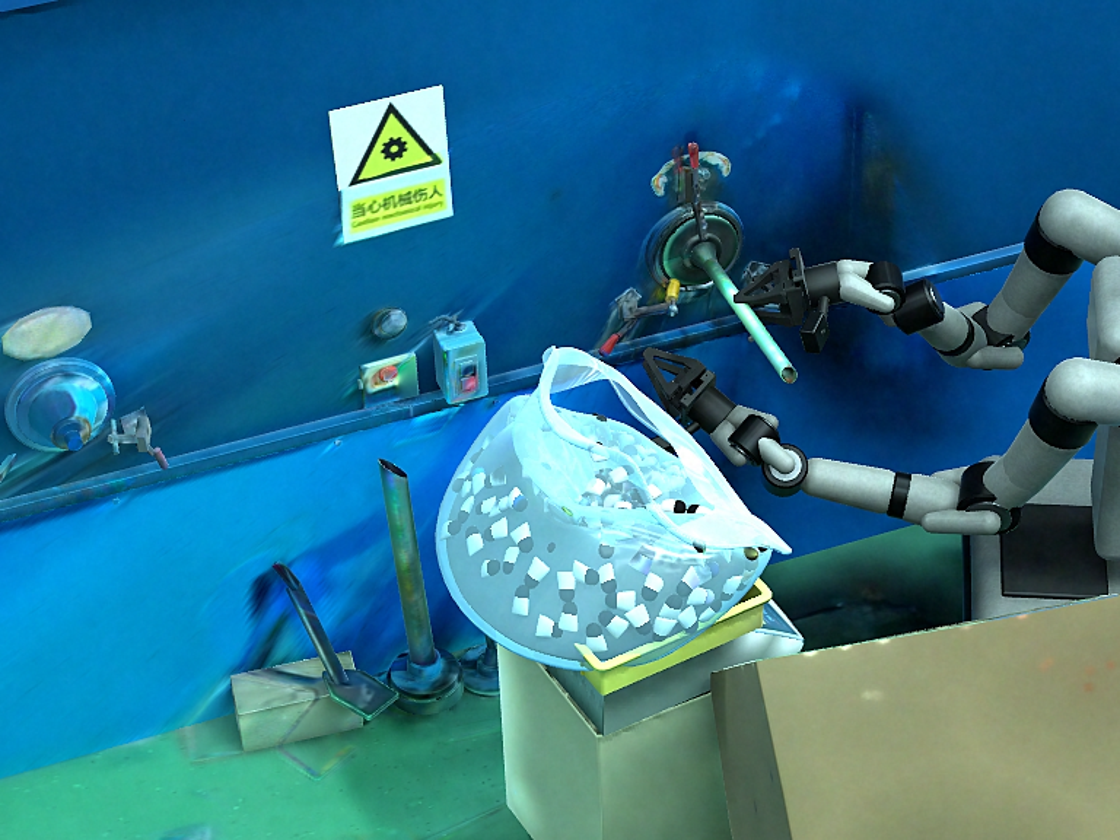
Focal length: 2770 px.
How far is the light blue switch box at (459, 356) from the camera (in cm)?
389.7
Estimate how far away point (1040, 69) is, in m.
3.913
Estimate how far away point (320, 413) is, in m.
3.820
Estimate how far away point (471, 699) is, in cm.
407.0
